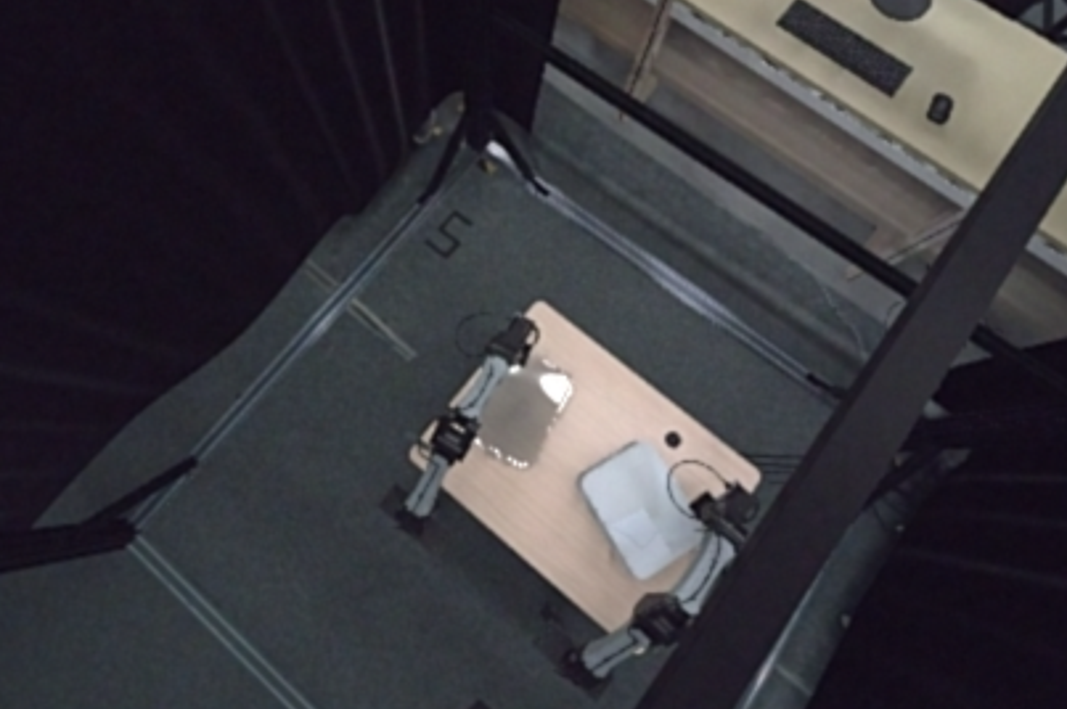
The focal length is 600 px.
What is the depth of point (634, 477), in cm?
158.2
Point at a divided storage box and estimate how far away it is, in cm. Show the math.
Position in the image: (639, 469)
Endpoints: (601, 533), (677, 485)
Size in pixels = √((677 − 601)² + (533 − 485)²) = 90 px
Real size ≈ 23.8 cm
Depth = focal length × real size / size in pixels = 600 × 23.8 / 90 = 158.7 cm
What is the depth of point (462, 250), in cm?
246.8
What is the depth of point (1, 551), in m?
1.532
